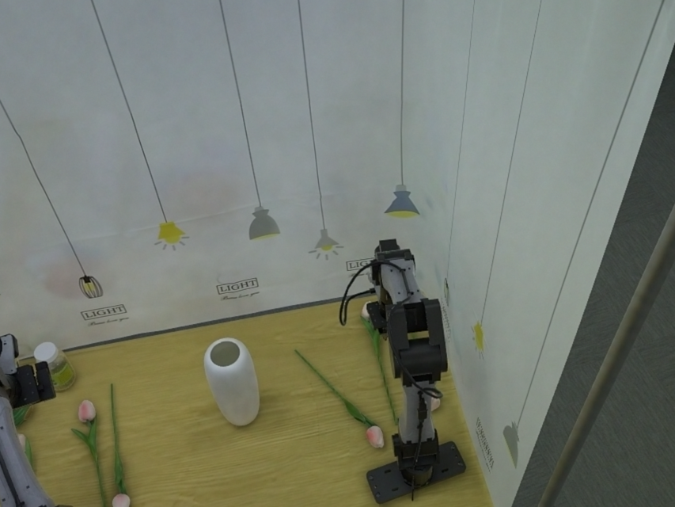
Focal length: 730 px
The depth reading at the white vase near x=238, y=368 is 4.7 ft.
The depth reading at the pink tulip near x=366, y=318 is 5.7 ft.
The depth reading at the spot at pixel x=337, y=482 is 4.9 ft.
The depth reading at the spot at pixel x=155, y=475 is 5.0 ft.
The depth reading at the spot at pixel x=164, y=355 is 5.6 ft.
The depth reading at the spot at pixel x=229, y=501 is 4.9 ft.
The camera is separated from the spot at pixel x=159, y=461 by 5.1 ft.
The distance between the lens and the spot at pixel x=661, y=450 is 7.5 ft.
